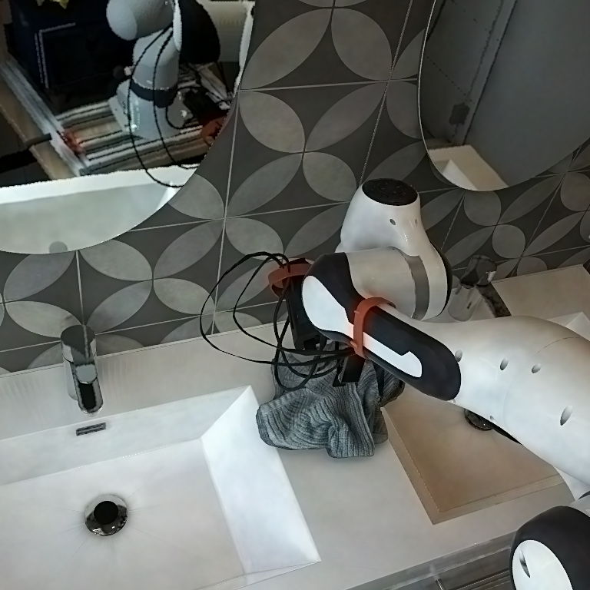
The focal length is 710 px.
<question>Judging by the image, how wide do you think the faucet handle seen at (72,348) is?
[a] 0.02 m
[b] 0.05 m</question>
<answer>[b] 0.05 m</answer>
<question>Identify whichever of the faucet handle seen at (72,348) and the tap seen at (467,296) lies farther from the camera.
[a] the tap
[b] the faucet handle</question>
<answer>[a] the tap</answer>
